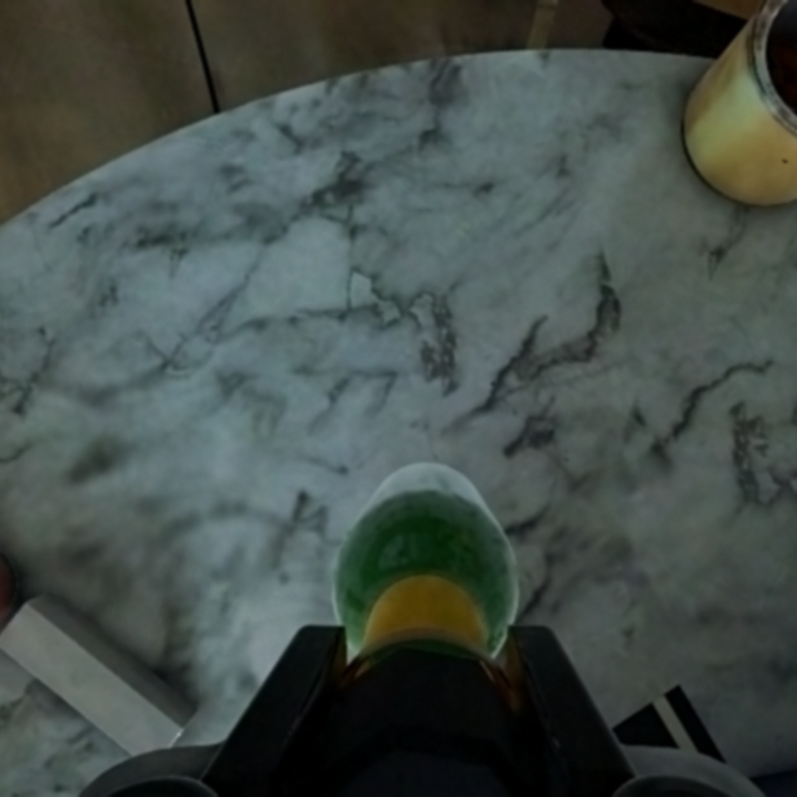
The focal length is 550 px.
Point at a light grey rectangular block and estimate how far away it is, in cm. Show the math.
Position in the image: (55, 631)
Edges: (16, 613), (175, 740)
Apparent span = √((175 - 16)² + (740 - 613)²) = 203 px
Physical span ≈ 9.5 cm
Distance = focal length × physical span / apparent span = 550 × 9.5 / 203 = 25.7 cm
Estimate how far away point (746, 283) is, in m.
0.288
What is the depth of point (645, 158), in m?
0.291
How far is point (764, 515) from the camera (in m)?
0.280
